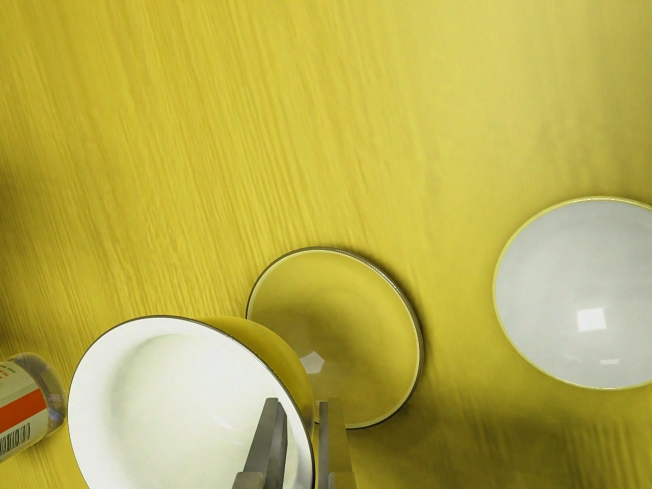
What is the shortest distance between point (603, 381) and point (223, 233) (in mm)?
199

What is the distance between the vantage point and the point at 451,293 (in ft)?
0.867

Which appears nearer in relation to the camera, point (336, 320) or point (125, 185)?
point (336, 320)

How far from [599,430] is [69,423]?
8.65 inches

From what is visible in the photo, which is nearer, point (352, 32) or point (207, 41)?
point (352, 32)

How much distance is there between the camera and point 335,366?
293mm

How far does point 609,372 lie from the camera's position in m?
0.215

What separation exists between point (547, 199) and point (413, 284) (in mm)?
73

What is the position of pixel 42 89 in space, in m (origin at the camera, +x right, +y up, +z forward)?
(-0.175, 0.096, 0.345)

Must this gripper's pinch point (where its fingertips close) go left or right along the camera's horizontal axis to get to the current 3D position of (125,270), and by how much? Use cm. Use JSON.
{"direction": "left", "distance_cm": 11.8}

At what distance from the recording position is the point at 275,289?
28.7 centimetres

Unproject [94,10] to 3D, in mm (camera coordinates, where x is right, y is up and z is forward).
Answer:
(-130, 132, 315)

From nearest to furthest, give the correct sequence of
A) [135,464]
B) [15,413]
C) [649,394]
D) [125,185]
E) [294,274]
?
[135,464]
[649,394]
[294,274]
[125,185]
[15,413]

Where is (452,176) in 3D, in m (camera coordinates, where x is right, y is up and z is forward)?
(0.057, 0.031, 0.252)

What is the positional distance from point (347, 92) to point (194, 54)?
9.0 centimetres

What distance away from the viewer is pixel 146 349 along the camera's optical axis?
0.204 metres

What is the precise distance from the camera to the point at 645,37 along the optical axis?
0.211m

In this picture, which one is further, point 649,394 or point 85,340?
point 85,340

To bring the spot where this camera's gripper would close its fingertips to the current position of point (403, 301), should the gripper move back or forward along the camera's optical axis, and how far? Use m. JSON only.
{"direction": "forward", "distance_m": 0.053}

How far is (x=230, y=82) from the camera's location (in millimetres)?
289

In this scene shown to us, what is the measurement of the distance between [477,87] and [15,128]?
0.964 ft

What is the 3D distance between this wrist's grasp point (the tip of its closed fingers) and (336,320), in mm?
94

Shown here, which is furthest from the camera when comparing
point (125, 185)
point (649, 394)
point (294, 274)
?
point (125, 185)

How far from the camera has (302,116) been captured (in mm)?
276

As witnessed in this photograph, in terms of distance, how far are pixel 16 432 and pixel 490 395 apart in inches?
11.75

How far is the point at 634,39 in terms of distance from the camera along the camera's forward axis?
8.35 inches

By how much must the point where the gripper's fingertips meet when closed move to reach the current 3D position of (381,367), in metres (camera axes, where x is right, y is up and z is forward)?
(0.036, 0.002, 0.081)
